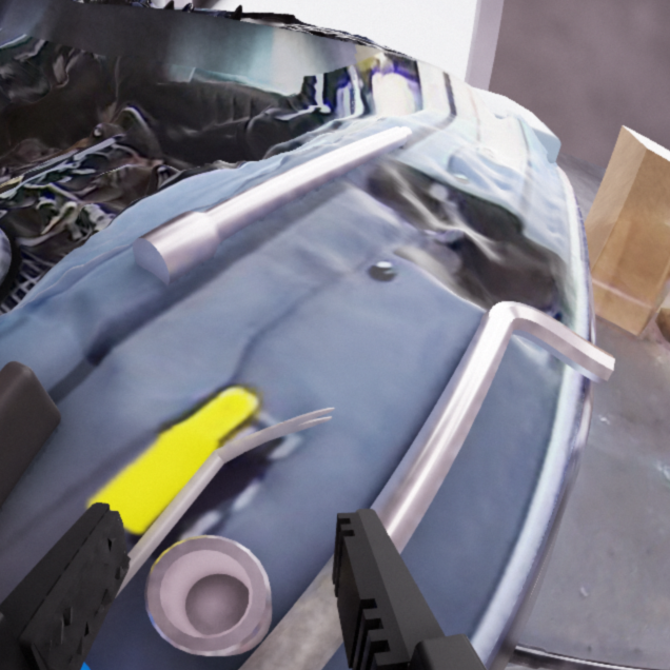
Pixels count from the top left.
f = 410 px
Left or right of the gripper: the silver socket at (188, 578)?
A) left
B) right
A)
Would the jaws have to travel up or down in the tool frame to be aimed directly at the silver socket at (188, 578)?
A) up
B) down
B)
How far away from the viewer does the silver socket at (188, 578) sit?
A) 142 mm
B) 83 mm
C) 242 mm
B)
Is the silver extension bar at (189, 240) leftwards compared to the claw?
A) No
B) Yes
B)
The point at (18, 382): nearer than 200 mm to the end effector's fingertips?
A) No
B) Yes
B)
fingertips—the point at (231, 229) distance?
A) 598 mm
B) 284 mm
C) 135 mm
C)
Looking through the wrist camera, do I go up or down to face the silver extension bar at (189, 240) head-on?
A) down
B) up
B)
